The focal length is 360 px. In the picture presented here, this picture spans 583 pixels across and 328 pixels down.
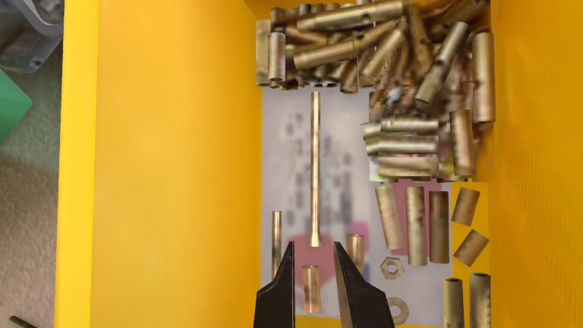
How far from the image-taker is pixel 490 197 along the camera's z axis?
0.539 feet

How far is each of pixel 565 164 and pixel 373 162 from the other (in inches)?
2.92

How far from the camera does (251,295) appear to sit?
0.601ft

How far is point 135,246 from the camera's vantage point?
10.1 centimetres

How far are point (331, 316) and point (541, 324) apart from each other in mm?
89

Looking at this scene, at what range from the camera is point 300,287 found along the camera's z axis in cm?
18.3

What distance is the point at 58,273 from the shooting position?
0.088m

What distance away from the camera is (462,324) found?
0.160 meters

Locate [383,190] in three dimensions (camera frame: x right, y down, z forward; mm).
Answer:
(43, 13, 169)

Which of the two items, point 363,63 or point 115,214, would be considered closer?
point 115,214

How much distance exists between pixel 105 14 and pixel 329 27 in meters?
0.104

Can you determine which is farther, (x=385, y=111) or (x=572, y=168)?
(x=385, y=111)

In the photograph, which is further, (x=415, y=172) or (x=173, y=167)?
(x=415, y=172)

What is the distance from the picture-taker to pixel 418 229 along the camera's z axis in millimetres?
165

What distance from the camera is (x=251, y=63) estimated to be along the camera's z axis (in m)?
0.186

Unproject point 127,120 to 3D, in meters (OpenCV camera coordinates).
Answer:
(-0.044, -0.012, 0.098)

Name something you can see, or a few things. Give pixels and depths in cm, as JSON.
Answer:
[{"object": "small gold nut", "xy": [398, 264], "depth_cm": 16.9}, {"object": "long gold rod", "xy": [315, 220], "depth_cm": 17.7}, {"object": "metal sleeve", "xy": [476, 304], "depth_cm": 15.9}]

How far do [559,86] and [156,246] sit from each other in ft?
0.427
